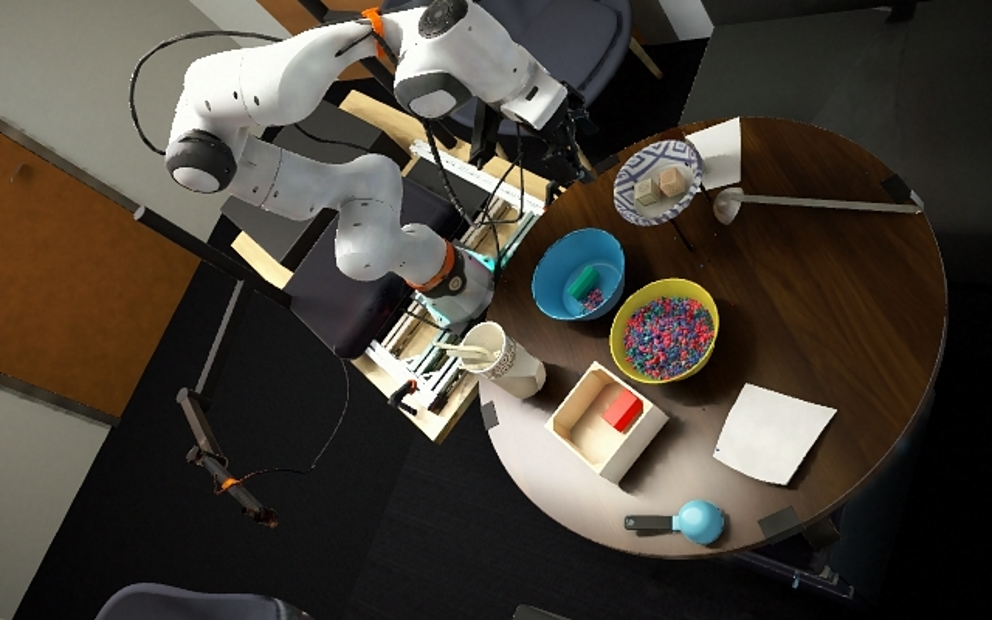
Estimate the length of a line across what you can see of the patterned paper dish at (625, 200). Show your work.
Physical size ≈ 15.5 cm
Opposite edges: (615, 207), (701, 158)
Size in the image = √((701 - 615)² + (207 - 158)²) = 99 px
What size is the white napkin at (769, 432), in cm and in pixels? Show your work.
Physical size ≈ 12.5 cm
Opposite edges: (728, 416), (809, 449)
Size in the image = √((809 - 728)² + (449 - 416)²) = 87 px
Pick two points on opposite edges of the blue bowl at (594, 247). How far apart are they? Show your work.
Physical size ≈ 15.8 cm
Opposite edges: (578, 229), (578, 318)
Size in the image = 318 - 229 = 89 px
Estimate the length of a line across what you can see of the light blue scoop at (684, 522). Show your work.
Physical size ≈ 14.5 cm
Opposite edges: (625, 522), (723, 522)
Size in the image = 723 - 625 = 98 px
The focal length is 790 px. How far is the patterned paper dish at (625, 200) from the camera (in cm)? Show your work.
Depth = focal length · physical size / size in the image = 790 · 15.5 / 99 = 123.7 cm
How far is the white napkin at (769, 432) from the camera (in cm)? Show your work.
Depth = focal length · physical size / size in the image = 790 · 12.5 / 87 = 113.5 cm
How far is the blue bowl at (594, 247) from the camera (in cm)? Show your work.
Depth = focal length · physical size / size in the image = 790 · 15.8 / 89 = 140.2 cm
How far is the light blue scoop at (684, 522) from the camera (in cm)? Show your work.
Depth = focal length · physical size / size in the image = 790 · 14.5 / 98 = 116.9 cm
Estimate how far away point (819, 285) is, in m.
1.175
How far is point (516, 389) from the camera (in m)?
1.340
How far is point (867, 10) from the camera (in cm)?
216.1
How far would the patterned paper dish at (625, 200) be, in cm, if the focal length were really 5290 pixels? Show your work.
Depth = focal length · physical size / size in the image = 5290 · 15.5 / 99 = 828.2 cm
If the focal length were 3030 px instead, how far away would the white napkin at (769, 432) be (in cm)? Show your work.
Depth = focal length · physical size / size in the image = 3030 · 12.5 / 87 = 435.3 cm
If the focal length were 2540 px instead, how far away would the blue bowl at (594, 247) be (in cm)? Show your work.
Depth = focal length · physical size / size in the image = 2540 · 15.8 / 89 = 450.9 cm
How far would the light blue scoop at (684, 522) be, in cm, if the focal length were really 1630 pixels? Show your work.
Depth = focal length · physical size / size in the image = 1630 · 14.5 / 98 = 241.2 cm
